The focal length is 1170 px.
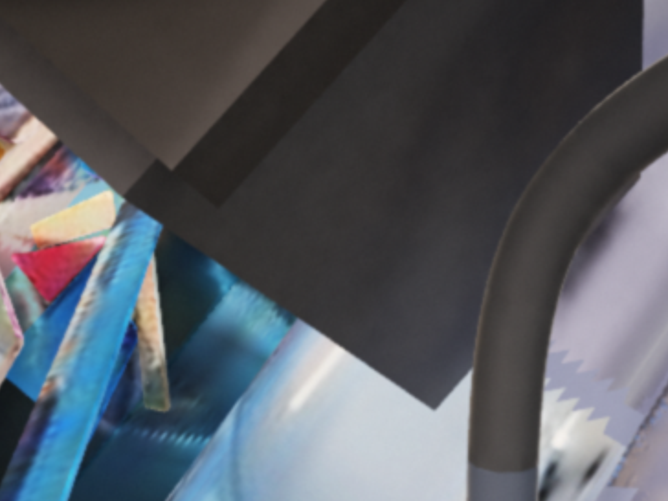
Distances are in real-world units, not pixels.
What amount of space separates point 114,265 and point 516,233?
1.150 feet

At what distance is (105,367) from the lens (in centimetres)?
45.3

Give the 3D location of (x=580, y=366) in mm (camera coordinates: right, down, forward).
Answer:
(112, 53, 527)

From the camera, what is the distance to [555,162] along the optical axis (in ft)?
0.736

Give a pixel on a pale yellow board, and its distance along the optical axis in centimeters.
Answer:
(100,219), 67.9 centimeters

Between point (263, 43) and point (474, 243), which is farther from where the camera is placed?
point (474, 243)

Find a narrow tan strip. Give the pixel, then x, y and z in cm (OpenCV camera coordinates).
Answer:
(156, 373), at (-9.6, 6.7, 64.3)

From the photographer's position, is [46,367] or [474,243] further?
[46,367]

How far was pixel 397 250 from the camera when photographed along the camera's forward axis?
1.099 feet

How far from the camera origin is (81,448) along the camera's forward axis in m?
0.385

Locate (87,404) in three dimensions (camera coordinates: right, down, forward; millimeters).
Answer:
(-90, 56, 431)

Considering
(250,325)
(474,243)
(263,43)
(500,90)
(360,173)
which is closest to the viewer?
(263,43)

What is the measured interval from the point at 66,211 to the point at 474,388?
482 mm

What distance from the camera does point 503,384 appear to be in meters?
0.235

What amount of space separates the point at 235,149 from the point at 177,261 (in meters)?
0.479

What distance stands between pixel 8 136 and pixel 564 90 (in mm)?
404

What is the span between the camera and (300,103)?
19.8 centimetres

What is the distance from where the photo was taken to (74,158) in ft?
2.287

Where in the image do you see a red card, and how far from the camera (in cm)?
[52,278], 67.7 cm

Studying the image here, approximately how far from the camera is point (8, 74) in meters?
0.217
